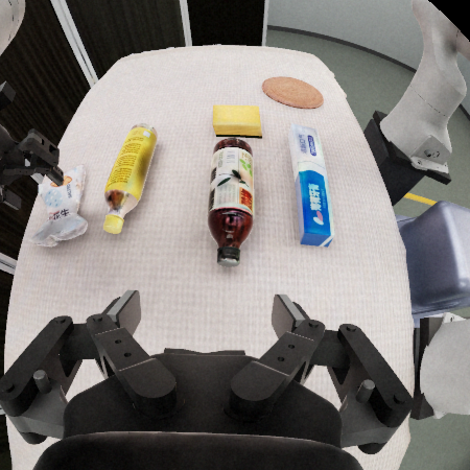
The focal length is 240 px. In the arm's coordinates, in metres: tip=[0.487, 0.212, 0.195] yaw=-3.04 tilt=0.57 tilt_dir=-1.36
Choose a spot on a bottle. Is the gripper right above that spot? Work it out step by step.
Bottle: pixel (119, 185)
Where the gripper would land: (214, 319)
Error right in the image ≈ -0.136 m
Error up in the image ≈ 0.174 m
Image right, in the arm's axes = (cos(yaw), sin(yaw)) = (cos(-3.04), sin(-3.04)) = (-0.995, -0.101)
Image up, in the arm's axes = (-sin(yaw), cos(yaw)) = (0.101, -0.995)
Move = error right · image right + error up · image up = -0.136 · (-0.995, -0.101) + 0.174 · (0.101, -0.995) = (0.153, -0.159) m
Target = tip + move = (0.487, 0.212) + (0.153, -0.159) = (0.640, 0.053) m
Length of the move = √(0.153² + (-0.159)²) = 0.221 m
Lined up (within 0.02 m)? 0.221 ≥ 0.02, so no
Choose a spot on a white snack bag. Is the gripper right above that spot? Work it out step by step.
White snack bag: pixel (71, 226)
Where the gripper would land: (214, 319)
Error right in the image ≈ -0.224 m
Error up in the image ≈ 0.125 m
Image right, in the arm's axes = (cos(yaw), sin(yaw)) = (cos(-3.04), sin(-3.04)) = (-0.995, -0.101)
Image up, in the arm's axes = (-sin(yaw), cos(yaw)) = (0.101, -0.995)
Move = error right · image right + error up · image up = -0.224 · (-0.995, -0.101) + 0.125 · (0.101, -0.995) = (0.236, -0.102) m
Target = tip + move = (0.487, 0.212) + (0.236, -0.102) = (0.723, 0.110) m
Length of the move = √(0.236² + (-0.102)²) = 0.257 m
Lined up (within 0.02 m)? 0.257 ≥ 0.02, so no
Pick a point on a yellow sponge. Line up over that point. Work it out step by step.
Yellow sponge: pixel (239, 125)
Where the gripper would land: (214, 319)
Error right in the image ≈ 0.041 m
Error up in the image ≈ 0.326 m
Image right, in the arm's axes = (cos(yaw), sin(yaw)) = (cos(-3.04), sin(-3.04)) = (-0.995, -0.101)
Image up, in the arm's axes = (-sin(yaw), cos(yaw)) = (0.101, -0.995)
Move = error right · image right + error up · image up = 0.041 · (-0.995, -0.101) + 0.326 · (0.101, -0.995) = (-0.008, -0.329) m
Target = tip + move = (0.487, 0.212) + (-0.008, -0.329) = (0.479, -0.117) m
Length of the move = √((-0.008)² + (-0.329)²) = 0.329 m
Lined up to begin with (within 0.02 m)? 0.329 ≥ 0.02, so no
